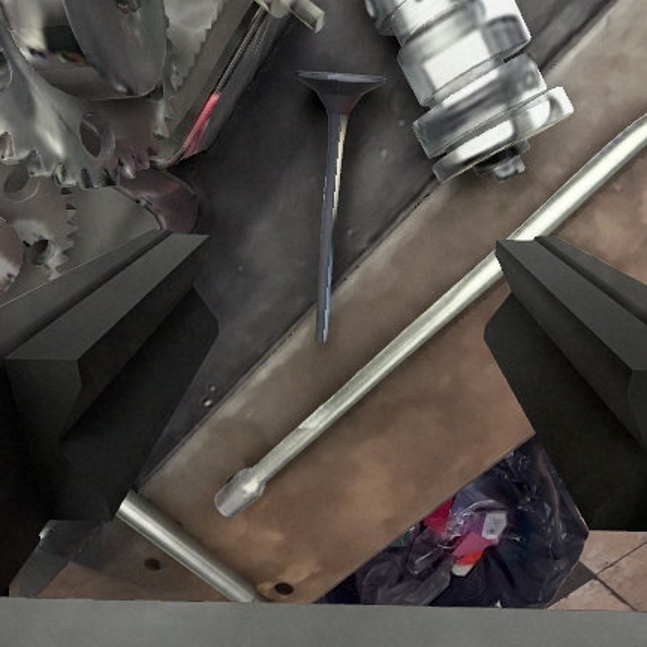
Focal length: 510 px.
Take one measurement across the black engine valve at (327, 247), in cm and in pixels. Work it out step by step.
True span ≈ 8.9 cm
Edge pixels: (321, 342), (340, 73)
Apparent span = √((340 - 321)² + (342 - 73)²) = 270 px
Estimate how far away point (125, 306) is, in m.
0.066
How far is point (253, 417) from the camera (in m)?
0.208
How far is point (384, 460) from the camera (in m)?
0.215
